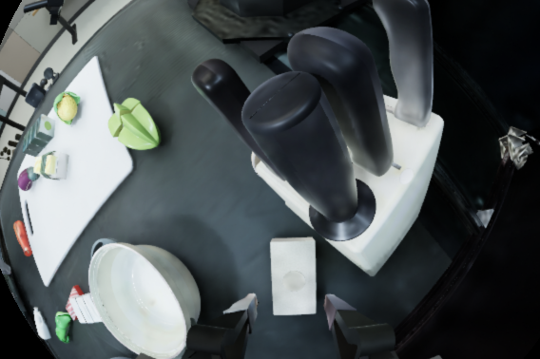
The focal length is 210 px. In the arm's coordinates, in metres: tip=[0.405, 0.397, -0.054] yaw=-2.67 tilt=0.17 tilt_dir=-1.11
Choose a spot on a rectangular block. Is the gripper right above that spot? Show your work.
Rectangular block: at (287, 274)
Where the gripper would land: (291, 294)
Gap right in the image ~ -0.003 m
Gap up in the image ~ 0.020 m
Image right, in the arm's axes = (cos(yaw), sin(yaw)) = (cos(-2.67), sin(-2.67)) = (-0.891, -0.454)
Image up, in the arm's axes = (-sin(yaw), cos(yaw)) = (0.454, -0.891)
Move = gap right * image right + gap up * image up = -0.003 * (-0.891, -0.454) + 0.020 * (0.454, -0.891) = (0.012, -0.016) m
Target = tip + move = (0.405, 0.397) + (0.012, -0.016) = (0.417, 0.381) m
Distance to move = sqrt(0.012**2 + (-0.016)**2) = 0.02000 m
Lined up (within 0.02 m)? 0.02000 >= 0.02, so no
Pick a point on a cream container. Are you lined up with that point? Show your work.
Cream container: at (135, 308)
Where the gripper would land: (291, 294)
Gap right in the image ~ -0.180 m
Gap up in the image ~ -0.055 m
Image right, in the arm's axes = (cos(yaw), sin(yaw)) = (cos(-2.67), sin(-2.67)) = (-0.891, -0.454)
Image up, in the arm's axes = (-sin(yaw), cos(yaw)) = (0.454, -0.891)
Move = gap right * image right + gap up * image up = -0.180 * (-0.891, -0.454) + (-0.055) * (0.454, -0.891) = (0.135, 0.131) m
Target = tip + move = (0.405, 0.397) + (0.135, 0.131) = (0.540, 0.528) m
Distance to move = sqrt(0.135**2 + 0.131**2) = 0.188 m
Lined up (within 0.02 m)? 0.188 >= 0.02, so no
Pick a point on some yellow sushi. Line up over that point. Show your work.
Yellow sushi: at (55, 170)
Where the gripper would land: (291, 294)
Gap right in the image ~ -0.337 m
Gap up in the image ~ 0.099 m
Image right, in the arm's axes = (cos(yaw), sin(yaw)) = (cos(-2.67), sin(-2.67)) = (-0.891, -0.454)
Image up, in the arm's axes = (-sin(yaw), cos(yaw)) = (0.454, -0.891)
Move = gap right * image right + gap up * image up = -0.337 * (-0.891, -0.454) + 0.099 * (0.454, -0.891) = (0.345, 0.065) m
Target = tip + move = (0.405, 0.397) + (0.345, 0.065) = (0.750, 0.462) m
Distance to move = sqrt(0.345**2 + 0.065**2) = 0.351 m
Already lined up (within 0.02 m)? 0.351 >= 0.02, so no
